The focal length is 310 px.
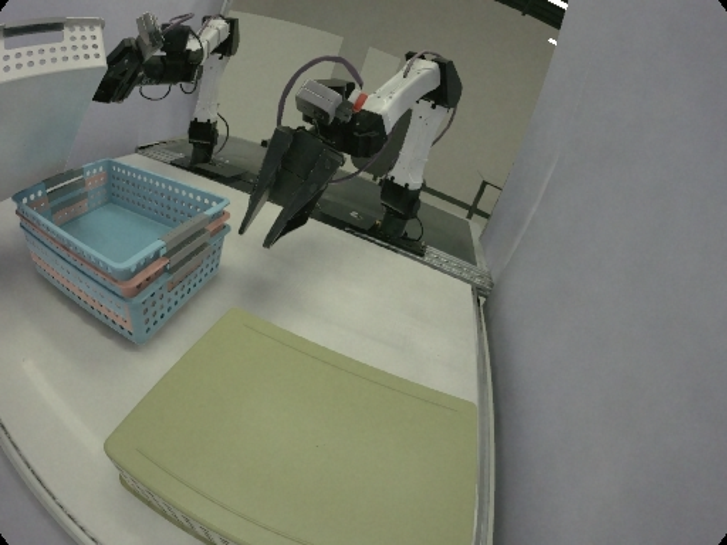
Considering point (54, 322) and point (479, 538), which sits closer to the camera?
point (479, 538)

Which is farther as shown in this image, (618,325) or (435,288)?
(435,288)

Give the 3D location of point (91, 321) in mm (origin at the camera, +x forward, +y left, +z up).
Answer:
(282, 347, -62)

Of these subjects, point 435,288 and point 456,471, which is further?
point 435,288

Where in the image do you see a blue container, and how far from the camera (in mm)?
(158,320), 310 mm

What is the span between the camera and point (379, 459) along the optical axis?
202 mm

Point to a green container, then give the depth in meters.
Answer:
(269,463), 0.175 meters

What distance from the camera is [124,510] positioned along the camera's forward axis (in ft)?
0.481

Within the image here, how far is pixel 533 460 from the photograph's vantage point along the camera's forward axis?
0.946ft

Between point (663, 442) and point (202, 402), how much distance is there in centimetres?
36.4

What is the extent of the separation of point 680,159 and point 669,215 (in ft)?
0.218

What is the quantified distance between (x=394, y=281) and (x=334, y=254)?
130 millimetres

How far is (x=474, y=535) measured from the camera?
22.9 centimetres

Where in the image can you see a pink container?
(172,259)

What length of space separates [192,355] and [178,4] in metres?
1.151

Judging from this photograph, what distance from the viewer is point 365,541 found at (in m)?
0.144

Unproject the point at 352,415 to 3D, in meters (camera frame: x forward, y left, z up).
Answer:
(0.230, 0.009, -0.115)

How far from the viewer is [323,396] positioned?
23.8 centimetres

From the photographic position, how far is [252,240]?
1.842 ft

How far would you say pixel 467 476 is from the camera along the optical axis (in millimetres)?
202
